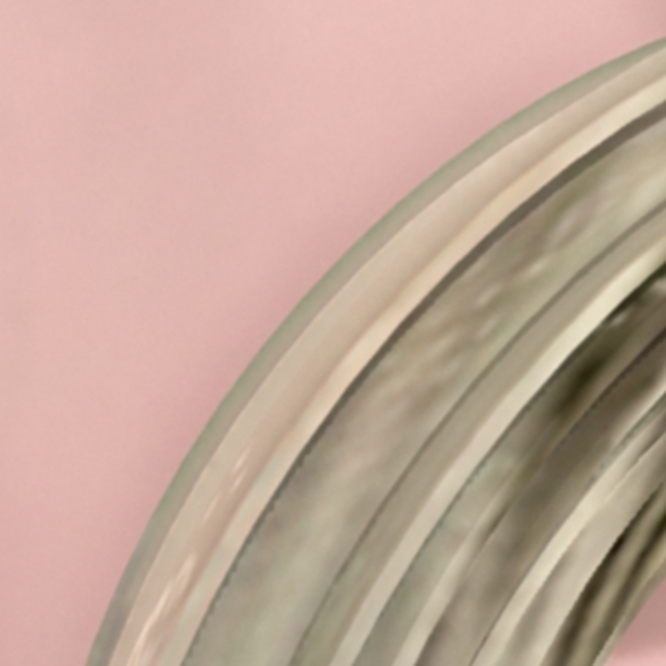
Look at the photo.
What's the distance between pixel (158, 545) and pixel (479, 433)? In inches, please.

~1.2in

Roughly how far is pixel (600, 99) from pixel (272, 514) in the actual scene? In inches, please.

~1.3in

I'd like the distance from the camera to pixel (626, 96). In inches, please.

~3.4in

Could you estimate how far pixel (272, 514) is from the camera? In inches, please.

~3.3in

